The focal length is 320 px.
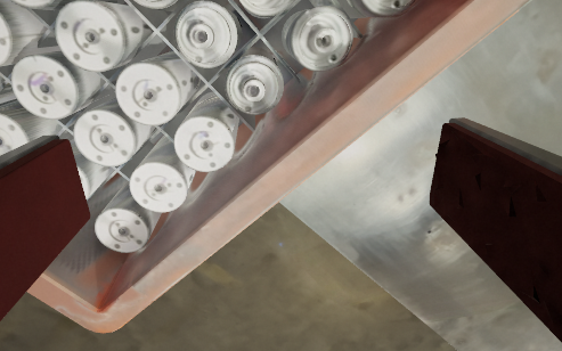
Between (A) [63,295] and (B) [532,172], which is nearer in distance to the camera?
(B) [532,172]

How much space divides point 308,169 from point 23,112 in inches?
7.38

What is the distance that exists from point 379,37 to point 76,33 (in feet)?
0.58

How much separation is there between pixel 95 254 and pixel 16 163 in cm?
20.6

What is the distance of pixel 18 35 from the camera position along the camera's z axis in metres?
0.17

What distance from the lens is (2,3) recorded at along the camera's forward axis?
0.17 metres

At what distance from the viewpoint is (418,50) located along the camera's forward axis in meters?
0.15

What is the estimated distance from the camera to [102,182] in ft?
0.77

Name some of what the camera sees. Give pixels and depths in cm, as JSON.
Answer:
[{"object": "silver metal cylinder", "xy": [325, 41], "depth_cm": 18.6}]

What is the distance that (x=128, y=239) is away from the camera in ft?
0.75

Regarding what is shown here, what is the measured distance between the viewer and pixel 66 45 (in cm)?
17.0

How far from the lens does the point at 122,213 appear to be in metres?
0.22

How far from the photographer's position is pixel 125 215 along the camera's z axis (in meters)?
0.22

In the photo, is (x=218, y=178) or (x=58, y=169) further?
(x=218, y=178)

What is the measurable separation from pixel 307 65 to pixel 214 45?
0.06 meters

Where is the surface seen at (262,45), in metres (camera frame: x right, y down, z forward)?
(-0.016, -0.112, 0.268)

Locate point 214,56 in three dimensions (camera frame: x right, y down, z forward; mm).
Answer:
(-40, -72, 187)

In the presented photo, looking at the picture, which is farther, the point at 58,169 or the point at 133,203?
the point at 133,203
